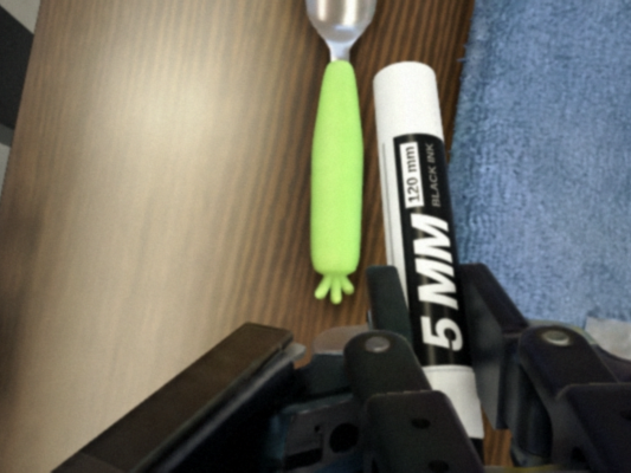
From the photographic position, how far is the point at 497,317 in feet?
0.450

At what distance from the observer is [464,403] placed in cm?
14.8

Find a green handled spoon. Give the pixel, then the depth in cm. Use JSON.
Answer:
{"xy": [327, 224], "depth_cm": 28.6}

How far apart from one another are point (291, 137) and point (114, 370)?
0.124 m

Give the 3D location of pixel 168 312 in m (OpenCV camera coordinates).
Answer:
(-0.062, 0.032, 0.304)

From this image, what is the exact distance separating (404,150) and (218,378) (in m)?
0.084

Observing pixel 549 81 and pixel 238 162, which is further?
pixel 238 162

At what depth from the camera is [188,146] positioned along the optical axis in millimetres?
309

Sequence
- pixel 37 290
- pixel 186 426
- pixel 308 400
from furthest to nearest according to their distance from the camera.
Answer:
pixel 37 290
pixel 308 400
pixel 186 426

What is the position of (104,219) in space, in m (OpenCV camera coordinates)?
(-0.090, -0.007, 0.306)

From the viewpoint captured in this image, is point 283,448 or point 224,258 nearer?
point 283,448

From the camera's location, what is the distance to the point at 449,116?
310 millimetres

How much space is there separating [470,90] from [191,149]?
120 mm

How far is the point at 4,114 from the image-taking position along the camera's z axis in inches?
20.76

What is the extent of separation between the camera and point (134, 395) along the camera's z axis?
0.302 meters

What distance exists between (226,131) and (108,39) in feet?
0.215

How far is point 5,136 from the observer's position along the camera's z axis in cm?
59.6

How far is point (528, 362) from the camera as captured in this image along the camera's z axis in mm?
121
